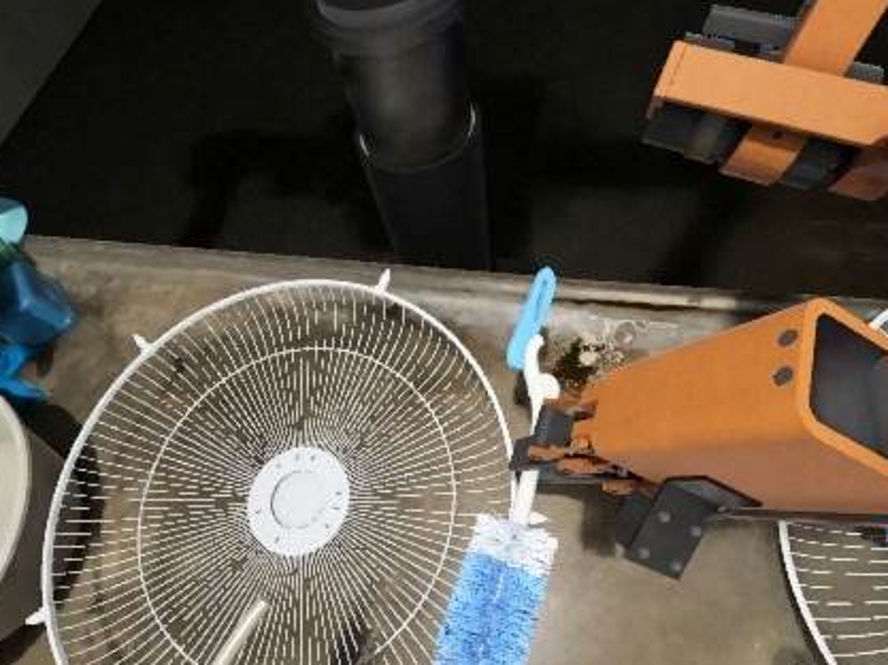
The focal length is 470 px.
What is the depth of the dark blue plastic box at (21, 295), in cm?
58.6
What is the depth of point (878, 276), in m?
1.411
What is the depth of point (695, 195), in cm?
162.6
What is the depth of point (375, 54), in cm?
42.0
